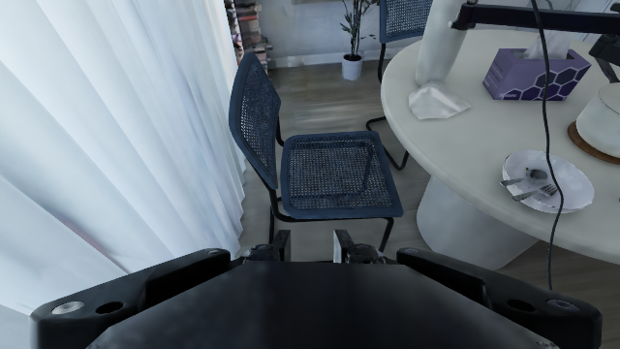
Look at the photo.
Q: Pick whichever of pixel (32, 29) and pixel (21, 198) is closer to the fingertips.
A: Pixel (21, 198).
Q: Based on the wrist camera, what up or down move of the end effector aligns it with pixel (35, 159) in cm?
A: Up 5.2cm.
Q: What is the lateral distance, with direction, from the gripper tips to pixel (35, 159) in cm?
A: Left 32.8cm.
